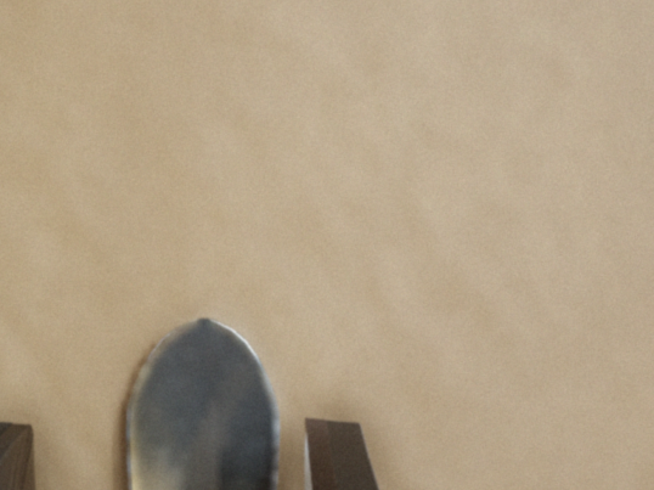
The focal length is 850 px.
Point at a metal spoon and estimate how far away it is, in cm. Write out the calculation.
Position in the image: (226, 428)
Edge pixels: (126, 423), (279, 423)
Span in the image = 279 − 126 = 153 px
Actual span ≈ 2.0 cm
Distance from the camera = focal length × actual span ÷ span in the image = 850 × 2.0 ÷ 153 = 11.1 cm
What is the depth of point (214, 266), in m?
0.113
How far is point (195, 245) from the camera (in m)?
0.113
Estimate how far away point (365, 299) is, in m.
0.113
